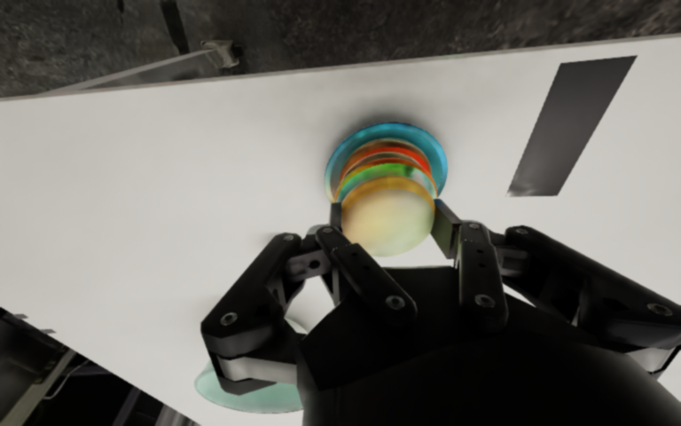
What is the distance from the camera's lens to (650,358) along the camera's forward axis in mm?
72

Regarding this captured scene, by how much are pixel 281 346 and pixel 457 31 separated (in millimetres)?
1021

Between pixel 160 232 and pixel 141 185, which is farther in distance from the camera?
pixel 160 232

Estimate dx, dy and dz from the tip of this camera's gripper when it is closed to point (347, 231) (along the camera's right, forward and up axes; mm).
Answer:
(-25, -12, -12)

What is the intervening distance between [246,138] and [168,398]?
700mm

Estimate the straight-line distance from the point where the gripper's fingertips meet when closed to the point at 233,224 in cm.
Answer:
15.4

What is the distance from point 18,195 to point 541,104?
433 millimetres

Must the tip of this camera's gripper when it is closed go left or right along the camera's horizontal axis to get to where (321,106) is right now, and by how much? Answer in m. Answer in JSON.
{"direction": "left", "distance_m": 0.043}

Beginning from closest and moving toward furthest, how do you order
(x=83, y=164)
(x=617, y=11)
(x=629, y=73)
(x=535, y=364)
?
(x=535, y=364) < (x=629, y=73) < (x=83, y=164) < (x=617, y=11)

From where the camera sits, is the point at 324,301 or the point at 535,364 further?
the point at 324,301

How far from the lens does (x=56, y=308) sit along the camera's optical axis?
1.107 feet

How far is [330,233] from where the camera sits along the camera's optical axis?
0.12m

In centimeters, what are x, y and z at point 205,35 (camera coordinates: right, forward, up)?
(-42.6, 79.5, 56.0)

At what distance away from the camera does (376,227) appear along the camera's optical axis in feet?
0.51

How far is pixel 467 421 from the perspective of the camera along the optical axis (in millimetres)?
33

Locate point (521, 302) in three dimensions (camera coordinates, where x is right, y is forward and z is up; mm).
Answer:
(57, 80, -28)

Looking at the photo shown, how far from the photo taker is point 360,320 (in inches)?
2.92

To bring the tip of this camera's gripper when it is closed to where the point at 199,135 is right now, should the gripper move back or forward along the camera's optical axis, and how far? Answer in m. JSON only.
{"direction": "forward", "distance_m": 0.020}

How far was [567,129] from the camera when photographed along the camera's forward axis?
18.9 centimetres

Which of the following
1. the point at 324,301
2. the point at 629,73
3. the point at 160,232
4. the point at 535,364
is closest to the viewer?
the point at 535,364

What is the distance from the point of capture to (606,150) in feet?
0.66

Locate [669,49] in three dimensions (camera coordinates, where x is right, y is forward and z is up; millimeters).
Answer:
(205, 158, 102)

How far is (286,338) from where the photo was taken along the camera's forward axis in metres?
0.08

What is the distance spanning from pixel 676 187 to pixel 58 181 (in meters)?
0.54

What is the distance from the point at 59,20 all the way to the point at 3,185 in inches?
38.28

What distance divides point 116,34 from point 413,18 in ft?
3.04
